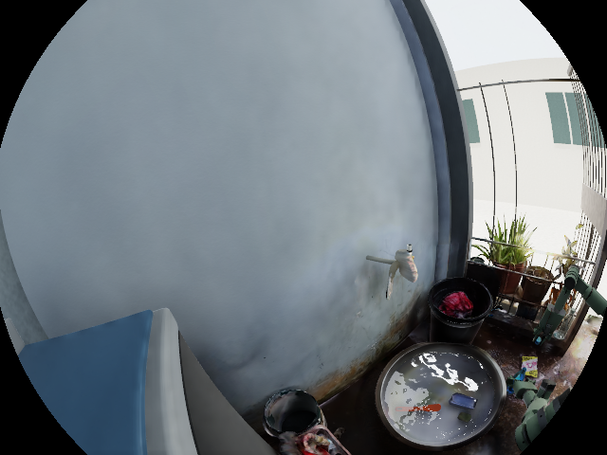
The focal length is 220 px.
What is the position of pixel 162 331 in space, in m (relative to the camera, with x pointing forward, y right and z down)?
(0.185, -0.156, 0.115)

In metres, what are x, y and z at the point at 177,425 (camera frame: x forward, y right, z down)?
(0.087, -0.088, 0.139)

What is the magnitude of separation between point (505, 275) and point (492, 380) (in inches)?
21.46

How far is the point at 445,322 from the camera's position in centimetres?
75.4

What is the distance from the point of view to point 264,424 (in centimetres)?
46.4

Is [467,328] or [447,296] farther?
[447,296]

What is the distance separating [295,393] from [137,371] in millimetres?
674

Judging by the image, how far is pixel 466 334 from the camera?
2.305 ft

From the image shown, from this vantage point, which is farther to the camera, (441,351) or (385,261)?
(441,351)

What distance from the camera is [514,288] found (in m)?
0.724

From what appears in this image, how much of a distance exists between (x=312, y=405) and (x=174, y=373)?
685mm

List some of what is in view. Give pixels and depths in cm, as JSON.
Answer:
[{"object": "round plant pot", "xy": [536, 295], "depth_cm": 59.2}]

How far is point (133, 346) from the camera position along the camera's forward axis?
141 mm

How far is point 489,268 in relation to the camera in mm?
822

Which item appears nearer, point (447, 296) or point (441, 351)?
point (441, 351)

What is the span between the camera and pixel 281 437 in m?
0.353

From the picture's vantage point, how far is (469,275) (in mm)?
944

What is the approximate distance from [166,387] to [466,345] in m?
1.102
